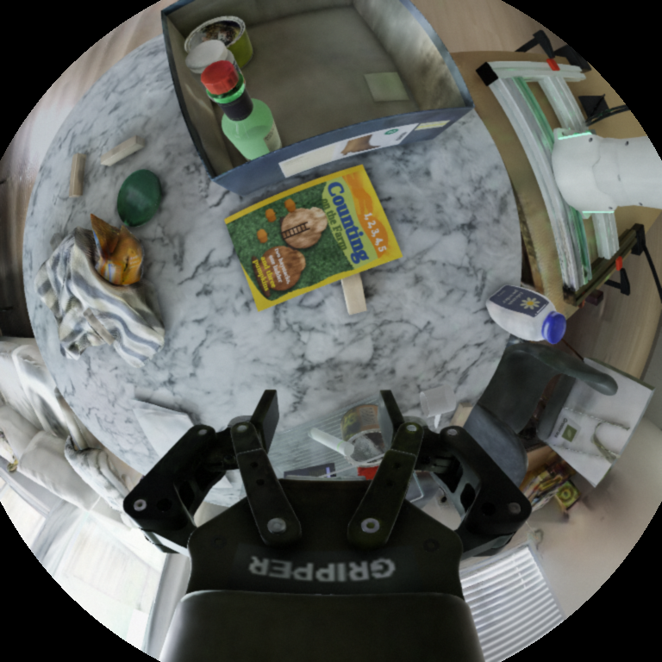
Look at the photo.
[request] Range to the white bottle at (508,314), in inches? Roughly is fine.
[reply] About 12 inches.
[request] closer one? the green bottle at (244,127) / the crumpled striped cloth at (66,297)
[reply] That would be the green bottle.
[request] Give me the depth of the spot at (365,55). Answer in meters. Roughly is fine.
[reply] Its depth is about 0.21 meters.
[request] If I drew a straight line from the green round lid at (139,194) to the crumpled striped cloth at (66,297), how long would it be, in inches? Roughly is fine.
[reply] Around 8 inches.
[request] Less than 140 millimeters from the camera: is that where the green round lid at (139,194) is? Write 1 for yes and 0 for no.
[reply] 0
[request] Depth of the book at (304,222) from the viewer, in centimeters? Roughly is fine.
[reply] It's 29 centimeters away.
